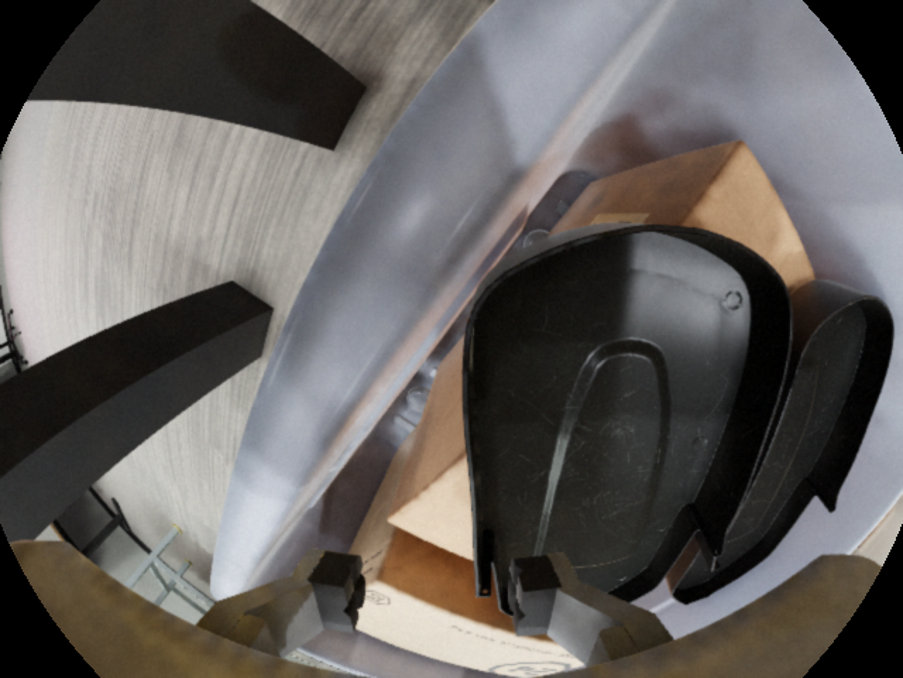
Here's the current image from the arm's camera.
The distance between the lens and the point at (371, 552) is 24.2 cm.
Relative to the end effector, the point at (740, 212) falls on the right.
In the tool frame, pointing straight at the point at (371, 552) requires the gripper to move down.
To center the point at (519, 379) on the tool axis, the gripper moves 3.3 cm right and 5.0 cm up.
